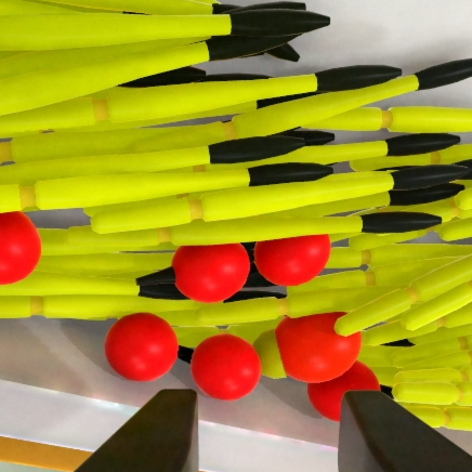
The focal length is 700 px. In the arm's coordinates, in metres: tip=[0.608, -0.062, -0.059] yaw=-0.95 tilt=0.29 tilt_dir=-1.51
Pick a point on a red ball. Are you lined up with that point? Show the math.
Red ball: pixel (145, 354)
Going straight down, the gripper lands at: (206, 288)
Offset right in the image ≈ -0.010 m
Offset up in the image ≈ -0.010 m
Image right, in the arm's axes = (cos(yaw), sin(yaw)) = (cos(-0.95), sin(-0.95)) = (0.582, -0.813)
Image up, in the arm's axes = (-sin(yaw), cos(yaw)) = (0.813, 0.582)
Move = offset right × image right + offset up × image up = -0.010 × (0.582, -0.813) + (-0.010) × (0.813, 0.582) = (-0.014, 0.002) m
New position = tip + move = (0.608, -0.062) + (-0.014, 0.002) = (0.594, -0.060) m
Distance to move = √((-0.014)² + 0.002²) = 0.014 m
Lined up (within 0.02 m)? 0.014 < 0.02, so yes
